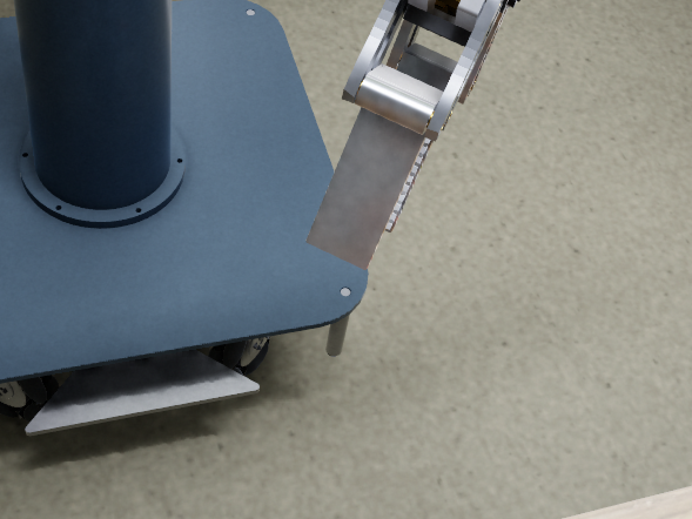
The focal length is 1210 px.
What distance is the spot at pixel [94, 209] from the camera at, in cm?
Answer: About 136 centimetres
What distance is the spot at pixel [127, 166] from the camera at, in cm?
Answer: About 132 centimetres
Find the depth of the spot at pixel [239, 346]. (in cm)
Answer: About 143 centimetres
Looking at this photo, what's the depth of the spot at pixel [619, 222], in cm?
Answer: About 179 centimetres
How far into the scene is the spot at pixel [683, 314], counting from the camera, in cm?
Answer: About 170 centimetres
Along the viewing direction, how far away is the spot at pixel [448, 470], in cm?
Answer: About 151 centimetres
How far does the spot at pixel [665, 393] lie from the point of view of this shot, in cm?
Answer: About 162 centimetres
